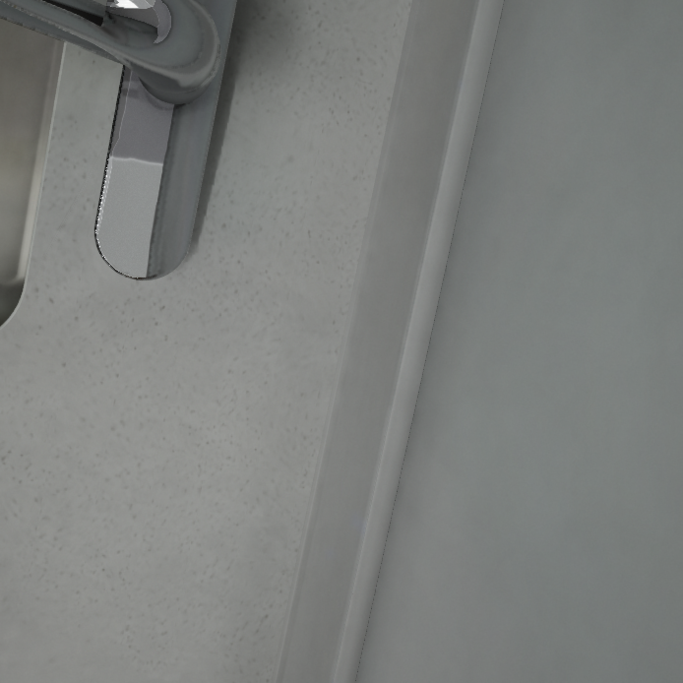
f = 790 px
**Question:** camera to the surface at (598, 122) distance pls
I need it in centimeters.
**Answer:** 30.5

**Question:** camera to the tap lever at (167, 18) distance pls
I need it in centimeters.
**Answer:** 36.8

**Question:** camera to the surface at (27, 183) distance pls
I need it in centimeters.
**Answer:** 59.7

**Question:** camera to the surface at (125, 651) distance pls
I need it in centimeters.
**Answer:** 51.9

**Question:** camera to the surface at (396, 567) distance pls
I need it in centimeters.
**Answer:** 42.3

**Question:** camera to the surface at (204, 311) distance pls
I need it in centimeters.
**Answer:** 49.8

**Question:** Is it more than 20 cm from the camera to the surface at (555, 138)?
**Answer:** yes

